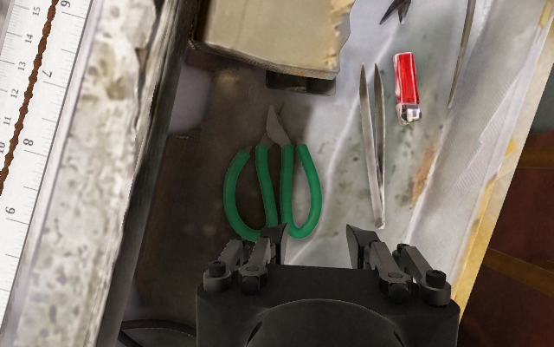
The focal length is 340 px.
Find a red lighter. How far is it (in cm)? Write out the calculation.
Location: (405, 68)
Edge pixels: (400, 53), (411, 123)
Size in the image = √((411 - 400)² + (123 - 53)²) = 71 px
Physical size ≈ 7.4 cm
Depth = focal length × physical size / size in the image = 340 × 7.4 / 71 = 35.4 cm
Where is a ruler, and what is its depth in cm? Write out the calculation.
Location: (36, 134)
Edge pixels: (13, 157), (46, 166)
Size in the image = √((46 - 13)² + (166 - 157)²) = 34 px
Physical size ≈ 1.2 cm
Depth = focal length × physical size / size in the image = 340 × 1.2 / 34 = 12.0 cm
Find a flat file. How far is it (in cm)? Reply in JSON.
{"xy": [466, 29], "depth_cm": 37.5}
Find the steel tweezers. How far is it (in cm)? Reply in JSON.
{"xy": [375, 173], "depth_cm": 37.0}
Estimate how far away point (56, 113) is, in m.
0.123
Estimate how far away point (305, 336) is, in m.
0.081
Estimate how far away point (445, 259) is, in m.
0.300
